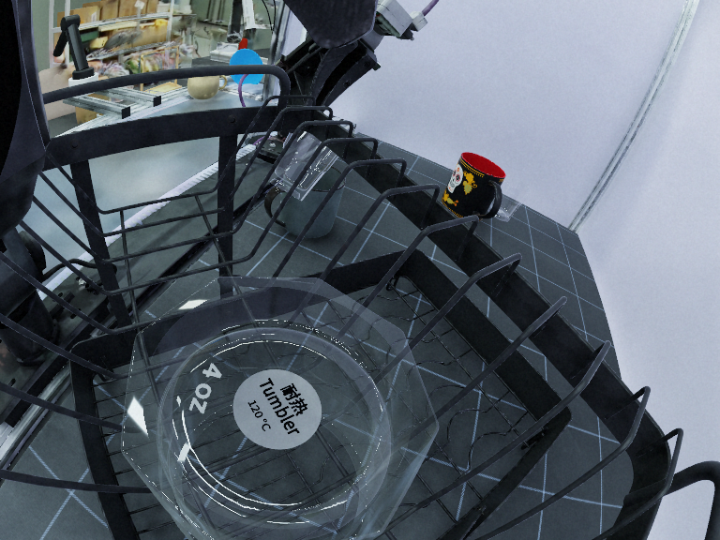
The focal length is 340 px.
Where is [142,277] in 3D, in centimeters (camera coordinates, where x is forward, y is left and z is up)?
(36.0, 27.1, -1.0)

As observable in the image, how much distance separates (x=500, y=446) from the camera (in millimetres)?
324

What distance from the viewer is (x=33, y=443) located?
18.1 cm

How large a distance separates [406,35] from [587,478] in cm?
37.9

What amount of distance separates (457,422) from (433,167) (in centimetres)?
67.2

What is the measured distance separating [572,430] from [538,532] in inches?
6.19

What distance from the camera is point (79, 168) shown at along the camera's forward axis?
138mm

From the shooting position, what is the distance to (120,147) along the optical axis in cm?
14.6

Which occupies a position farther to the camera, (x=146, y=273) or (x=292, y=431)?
(x=146, y=273)

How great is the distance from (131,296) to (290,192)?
0.088m

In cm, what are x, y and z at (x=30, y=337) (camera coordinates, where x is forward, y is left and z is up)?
(6.4, 9.6, -2.0)

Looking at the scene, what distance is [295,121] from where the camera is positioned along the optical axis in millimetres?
205

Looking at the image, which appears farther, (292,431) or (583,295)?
(583,295)

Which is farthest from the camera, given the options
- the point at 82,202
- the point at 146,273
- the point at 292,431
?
the point at 146,273

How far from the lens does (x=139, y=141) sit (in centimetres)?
15.1

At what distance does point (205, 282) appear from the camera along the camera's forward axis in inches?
15.29

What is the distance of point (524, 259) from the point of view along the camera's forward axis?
0.631 metres
